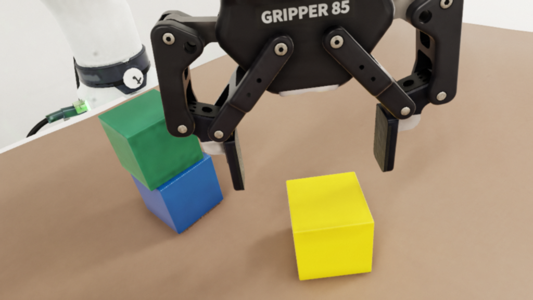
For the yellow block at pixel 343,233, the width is 48 mm.
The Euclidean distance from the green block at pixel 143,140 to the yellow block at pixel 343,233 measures 142 mm.
